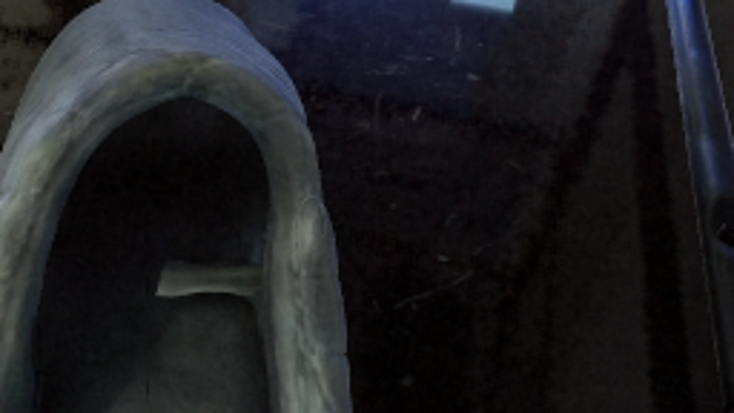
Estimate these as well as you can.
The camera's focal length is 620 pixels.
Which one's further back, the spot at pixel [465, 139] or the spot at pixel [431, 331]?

the spot at pixel [465, 139]

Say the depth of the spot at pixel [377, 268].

8.6 in

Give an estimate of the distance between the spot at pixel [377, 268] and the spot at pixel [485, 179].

2.5 in

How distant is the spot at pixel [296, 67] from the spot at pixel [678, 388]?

7.7 in

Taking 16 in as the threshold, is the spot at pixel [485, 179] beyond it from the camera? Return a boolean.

false

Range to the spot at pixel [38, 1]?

12.4 in

